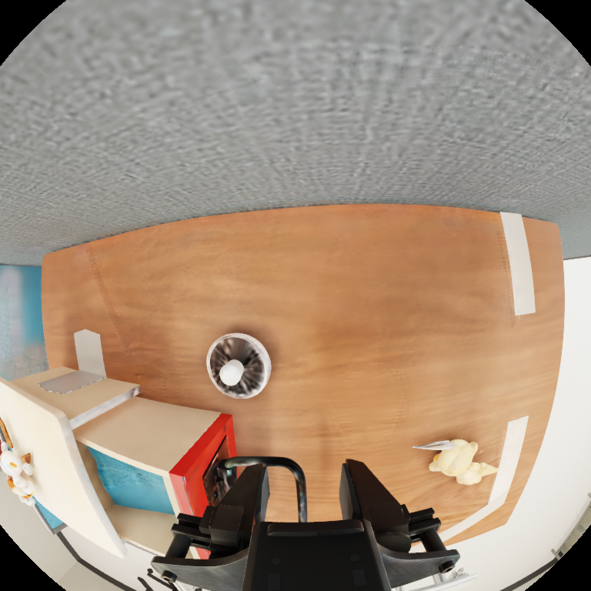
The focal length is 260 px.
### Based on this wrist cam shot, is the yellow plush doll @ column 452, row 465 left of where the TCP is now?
No

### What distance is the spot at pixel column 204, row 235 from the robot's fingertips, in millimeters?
178 mm

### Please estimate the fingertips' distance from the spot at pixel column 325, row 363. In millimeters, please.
89 mm

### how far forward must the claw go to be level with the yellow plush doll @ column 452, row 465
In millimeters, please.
41 mm

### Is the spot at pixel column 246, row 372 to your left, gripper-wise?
Yes

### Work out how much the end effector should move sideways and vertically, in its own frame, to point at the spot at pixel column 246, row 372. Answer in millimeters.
Left by 38 mm / up by 34 mm

